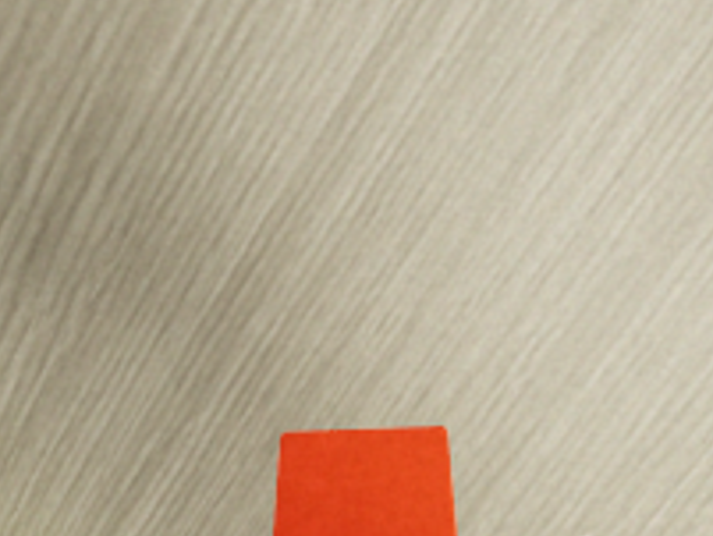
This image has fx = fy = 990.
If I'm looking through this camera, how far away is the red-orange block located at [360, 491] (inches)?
5.4 inches
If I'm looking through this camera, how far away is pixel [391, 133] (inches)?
7.6 inches
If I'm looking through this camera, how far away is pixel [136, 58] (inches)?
7.5 inches
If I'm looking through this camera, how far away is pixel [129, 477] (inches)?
8.4 inches
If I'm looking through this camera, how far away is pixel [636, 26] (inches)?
7.4 inches
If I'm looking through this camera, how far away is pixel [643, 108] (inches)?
7.6 inches
